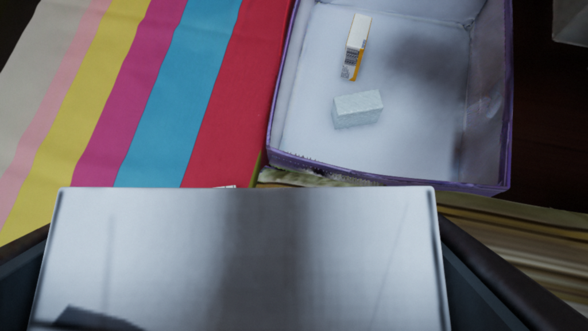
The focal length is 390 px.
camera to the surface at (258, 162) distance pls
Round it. approximately 39 cm
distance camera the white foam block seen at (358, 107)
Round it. approximately 47 cm
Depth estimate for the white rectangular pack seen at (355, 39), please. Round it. approximately 47 cm
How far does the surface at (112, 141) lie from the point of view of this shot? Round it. approximately 40 cm
